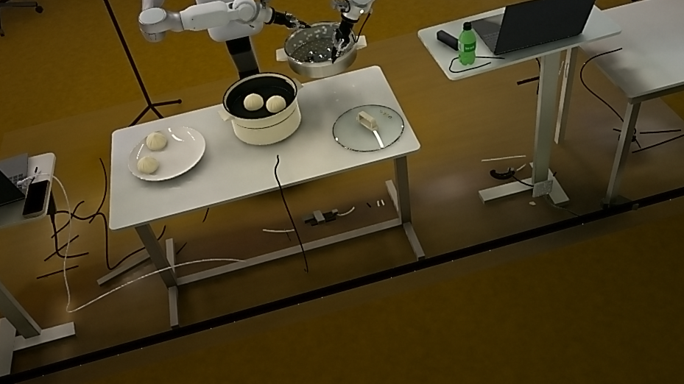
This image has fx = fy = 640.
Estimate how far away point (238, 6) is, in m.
2.468
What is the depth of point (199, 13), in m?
2.433
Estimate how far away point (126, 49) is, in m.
3.477
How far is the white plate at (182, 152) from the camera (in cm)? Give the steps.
Physical size ~ 31.1 cm
Opposite edges: (131, 171), (202, 135)
Size in the image = sqrt((202 - 131)**2 + (171 - 135)**2) = 80 px
Depth = focal length * physical size / size in the image = 640 * 31.1 / 80 = 248.8 cm
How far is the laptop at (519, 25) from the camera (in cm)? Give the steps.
Physical size ~ 42.5 cm
Opposite edges: (479, 36), (592, 7)
Size in the image = sqrt((592 - 479)**2 + (36 - 7)**2) = 117 px
Depth = focal length * physical size / size in the image = 640 * 42.5 / 117 = 232.5 cm
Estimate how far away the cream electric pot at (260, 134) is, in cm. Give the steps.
Physical size ~ 27.1 cm
Opposite edges: (236, 136), (301, 117)
Size in the image = sqrt((301 - 236)**2 + (136 - 117)**2) = 68 px
Depth = focal length * physical size / size in the image = 640 * 27.1 / 68 = 255.1 cm
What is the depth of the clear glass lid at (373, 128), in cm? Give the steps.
Physical size ~ 28.3 cm
Opposite edges: (332, 128), (403, 128)
Size in the image = 403 - 332 = 71 px
Depth = focal length * physical size / size in the image = 640 * 28.3 / 71 = 255.1 cm
